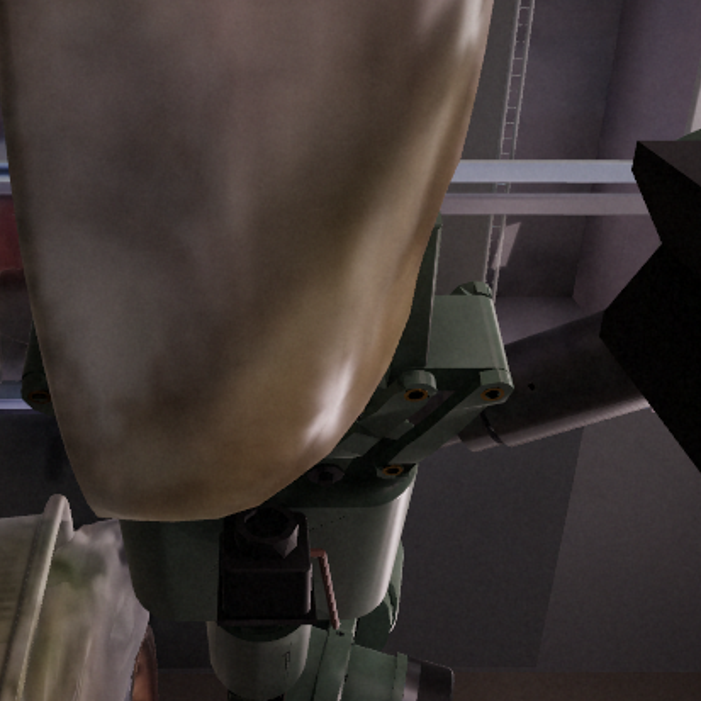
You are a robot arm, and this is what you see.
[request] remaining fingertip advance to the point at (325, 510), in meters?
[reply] 0.118 m forward.
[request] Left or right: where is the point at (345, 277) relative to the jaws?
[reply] It's right for the point at (345, 277).
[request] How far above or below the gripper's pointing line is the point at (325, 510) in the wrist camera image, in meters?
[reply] Shift 0.143 m down to line up.
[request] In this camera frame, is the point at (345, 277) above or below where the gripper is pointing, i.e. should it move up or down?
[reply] Shift down, then it points at the point at (345, 277).
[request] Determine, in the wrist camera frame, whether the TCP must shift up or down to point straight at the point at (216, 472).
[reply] Needs to go down.
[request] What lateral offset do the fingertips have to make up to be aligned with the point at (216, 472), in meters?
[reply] My estimate is 0.004 m to the left.
